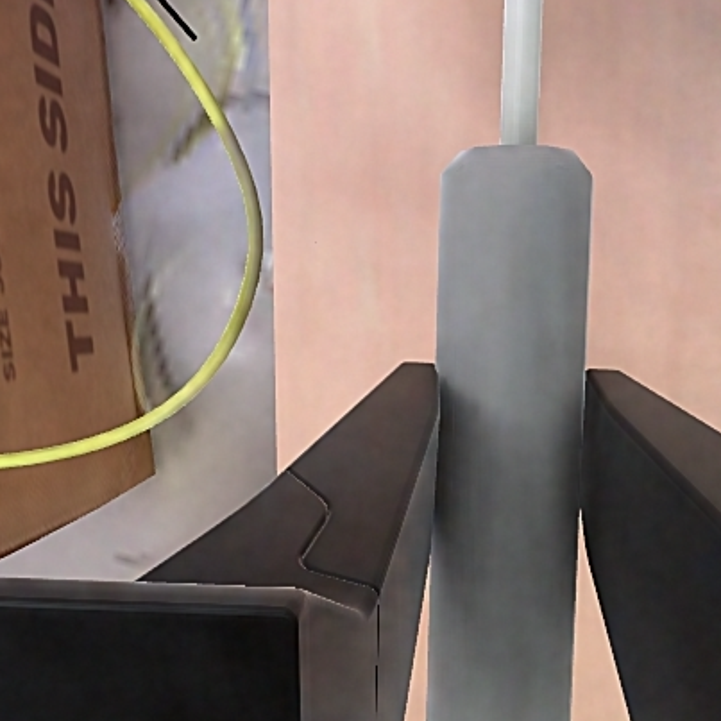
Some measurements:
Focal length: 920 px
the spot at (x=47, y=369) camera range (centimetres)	41.6
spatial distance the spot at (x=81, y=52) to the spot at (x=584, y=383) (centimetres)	45.3
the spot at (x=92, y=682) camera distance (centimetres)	3.6
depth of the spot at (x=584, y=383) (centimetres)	10.1
